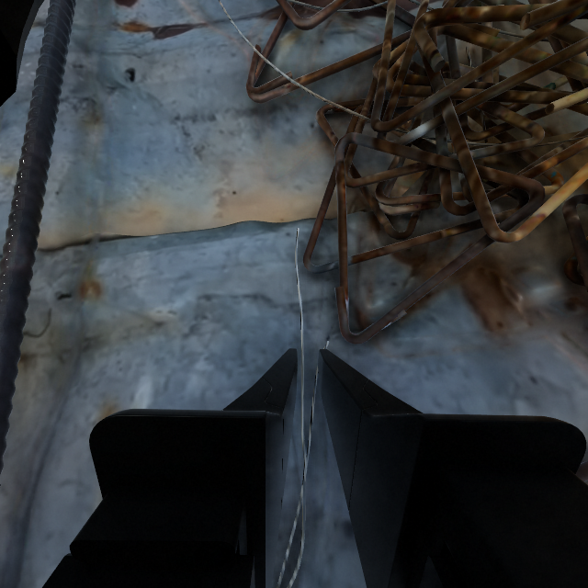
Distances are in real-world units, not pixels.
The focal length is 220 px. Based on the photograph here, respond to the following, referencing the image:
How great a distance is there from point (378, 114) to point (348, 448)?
15.8 centimetres

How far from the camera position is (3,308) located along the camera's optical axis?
0.109m

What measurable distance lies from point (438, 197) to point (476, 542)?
0.513 ft

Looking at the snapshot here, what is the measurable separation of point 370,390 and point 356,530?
0.124 ft

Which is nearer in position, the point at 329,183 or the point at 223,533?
the point at 223,533

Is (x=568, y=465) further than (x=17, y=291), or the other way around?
(x=17, y=291)

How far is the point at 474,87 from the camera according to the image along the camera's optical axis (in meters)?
0.134

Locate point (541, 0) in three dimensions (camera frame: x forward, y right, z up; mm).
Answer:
(130, 147, 174)

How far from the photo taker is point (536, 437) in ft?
0.119

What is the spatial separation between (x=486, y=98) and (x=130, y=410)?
0.189 metres

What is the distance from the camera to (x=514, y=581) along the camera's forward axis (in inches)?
0.99

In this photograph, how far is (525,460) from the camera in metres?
0.038

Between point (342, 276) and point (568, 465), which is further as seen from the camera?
point (342, 276)

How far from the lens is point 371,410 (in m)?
0.057

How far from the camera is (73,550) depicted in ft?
0.104

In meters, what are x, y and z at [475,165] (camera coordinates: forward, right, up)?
(0.109, 0.091, 0.064)

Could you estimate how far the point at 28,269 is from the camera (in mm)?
119

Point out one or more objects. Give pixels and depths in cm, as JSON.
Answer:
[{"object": "rusty stirrup", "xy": [521, 123], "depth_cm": 12.8}]
